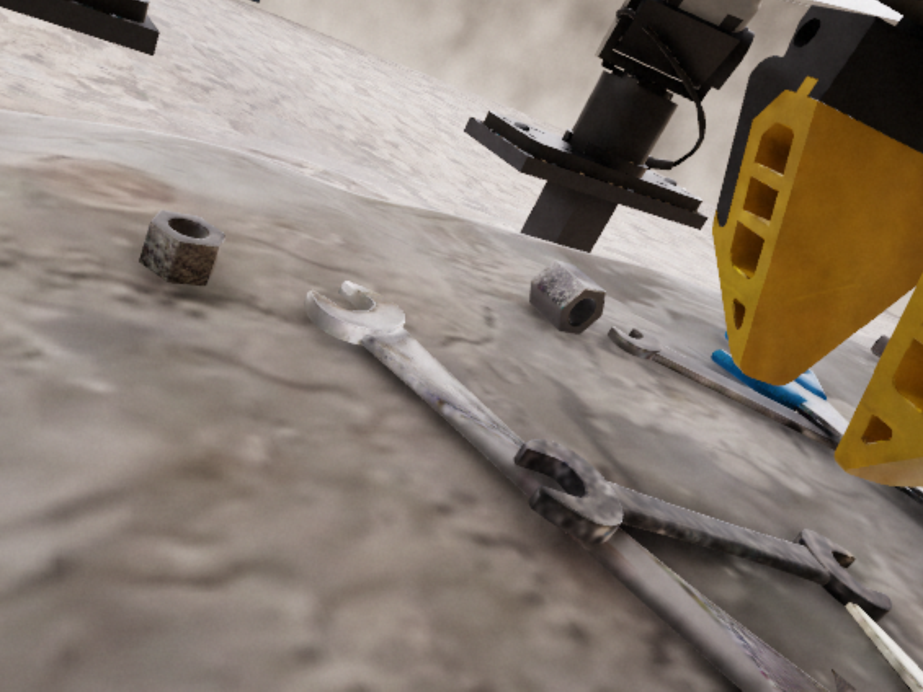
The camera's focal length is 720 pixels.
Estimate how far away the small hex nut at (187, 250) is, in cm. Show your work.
Physical span ≈ 1.8 cm
Edges: (145, 236), (217, 260)
Span in pixels = √((217 − 145)² + (260 − 236)²) = 76 px
Distance from the camera = focal length × physical span ÷ span in pixels = 720 × 1.8 ÷ 76 = 17.1 cm
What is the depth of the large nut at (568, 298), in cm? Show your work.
Physical span ≈ 2.7 cm
Edges: (541, 271), (593, 323)
Span in pixels = √((593 − 541)² + (323 − 271)²) = 74 px
Distance from the camera = focal length × physical span ÷ span in pixels = 720 × 2.7 ÷ 74 = 26.3 cm
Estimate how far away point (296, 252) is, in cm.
22.4
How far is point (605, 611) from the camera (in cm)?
13.7
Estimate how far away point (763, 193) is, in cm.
16.4
